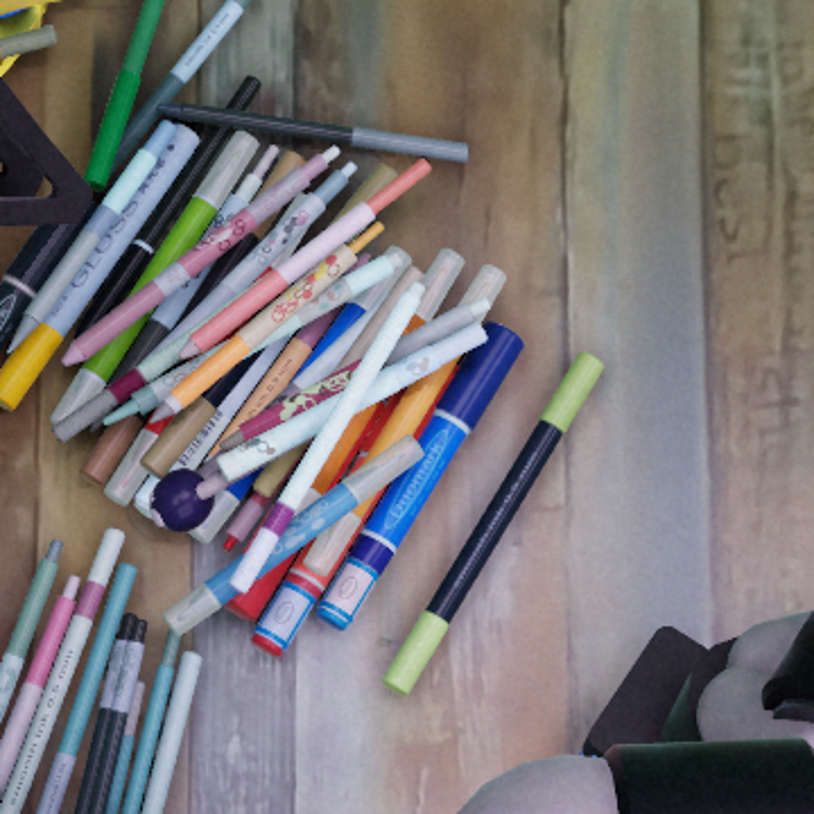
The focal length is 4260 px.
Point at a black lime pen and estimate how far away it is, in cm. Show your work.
Location: (478, 543)
Edge pixels: (392, 691), (594, 355)
Size in the image = √((594 − 392)² + (691 − 355)²) = 392 px
Real size ≈ 17.1 cm
Distance = focal length × real size ÷ size in the image = 4260 × 17.1 ÷ 392 = 185.8 cm
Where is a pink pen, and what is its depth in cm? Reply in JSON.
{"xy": [35, 693], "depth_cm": 177.8}
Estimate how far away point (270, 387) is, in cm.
182.1
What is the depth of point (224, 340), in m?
1.82
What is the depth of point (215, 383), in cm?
180.3
